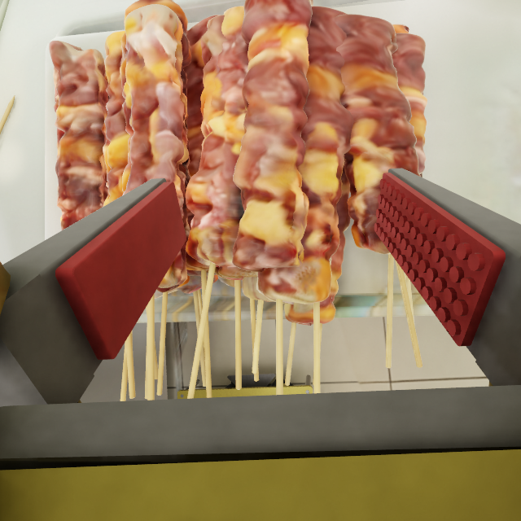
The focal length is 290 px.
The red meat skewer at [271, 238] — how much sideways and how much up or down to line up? 0.4 cm to the left, 4.4 cm down
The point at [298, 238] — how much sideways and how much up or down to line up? 1.3 cm to the right, 4.6 cm down
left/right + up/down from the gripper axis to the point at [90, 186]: 17.7 cm to the left, 4.3 cm down
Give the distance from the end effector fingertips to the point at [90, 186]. 25.4 cm
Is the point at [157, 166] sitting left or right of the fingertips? Left
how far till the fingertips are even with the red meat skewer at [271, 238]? 6.0 cm
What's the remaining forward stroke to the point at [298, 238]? 6.5 cm
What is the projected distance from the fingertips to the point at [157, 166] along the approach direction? 10.6 cm
